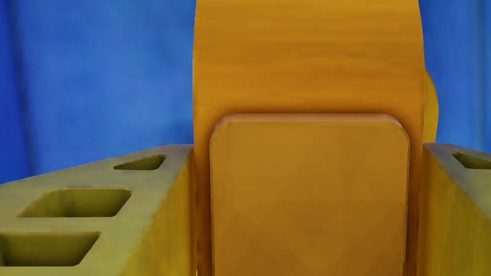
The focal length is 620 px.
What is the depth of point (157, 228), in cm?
6.6
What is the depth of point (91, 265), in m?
0.054
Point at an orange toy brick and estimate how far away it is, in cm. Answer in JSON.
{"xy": [339, 157], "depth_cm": 8.2}
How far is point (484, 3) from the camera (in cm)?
16.2
